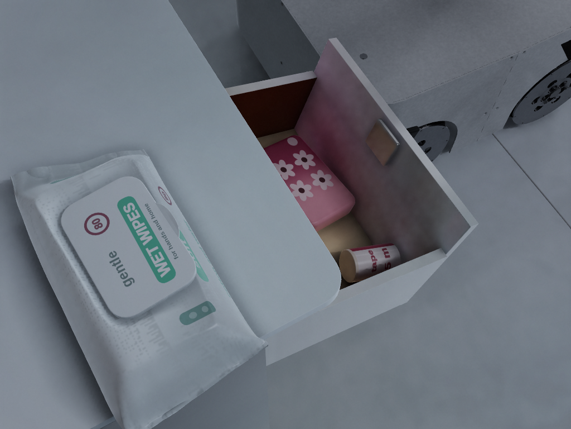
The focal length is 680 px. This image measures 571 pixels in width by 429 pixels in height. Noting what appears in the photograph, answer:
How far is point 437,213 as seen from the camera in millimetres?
762

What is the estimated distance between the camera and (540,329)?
1.229m

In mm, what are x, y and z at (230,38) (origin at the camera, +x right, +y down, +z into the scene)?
(-125, -395, 1529)

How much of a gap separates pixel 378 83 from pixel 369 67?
0.115 ft

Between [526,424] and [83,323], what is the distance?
930mm

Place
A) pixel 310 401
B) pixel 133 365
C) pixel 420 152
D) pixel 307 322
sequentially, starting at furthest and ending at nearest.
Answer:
pixel 310 401 → pixel 420 152 → pixel 307 322 → pixel 133 365

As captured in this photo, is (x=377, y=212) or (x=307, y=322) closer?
(x=307, y=322)

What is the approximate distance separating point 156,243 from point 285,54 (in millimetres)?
861

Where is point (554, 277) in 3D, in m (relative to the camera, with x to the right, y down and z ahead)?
(0.504, 0.119, 1.275)

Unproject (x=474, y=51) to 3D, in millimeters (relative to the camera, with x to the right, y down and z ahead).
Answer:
(309, -266, 1115)

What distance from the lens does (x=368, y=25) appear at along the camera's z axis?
3.731 ft

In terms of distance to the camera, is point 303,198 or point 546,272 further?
point 546,272

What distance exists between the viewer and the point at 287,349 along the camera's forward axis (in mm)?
739

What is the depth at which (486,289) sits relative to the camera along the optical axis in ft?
4.142

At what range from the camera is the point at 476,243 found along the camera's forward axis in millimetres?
1305

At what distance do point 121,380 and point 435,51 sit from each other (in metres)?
0.855

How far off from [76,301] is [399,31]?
0.836 meters

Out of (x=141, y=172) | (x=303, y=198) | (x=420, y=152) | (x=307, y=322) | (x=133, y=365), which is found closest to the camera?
(x=133, y=365)

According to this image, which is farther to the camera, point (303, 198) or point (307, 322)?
point (303, 198)

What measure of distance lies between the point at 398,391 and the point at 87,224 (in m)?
0.832

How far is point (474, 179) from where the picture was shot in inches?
53.92

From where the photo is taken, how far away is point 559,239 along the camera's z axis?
1.311 m

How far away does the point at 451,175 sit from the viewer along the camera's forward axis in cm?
137.3
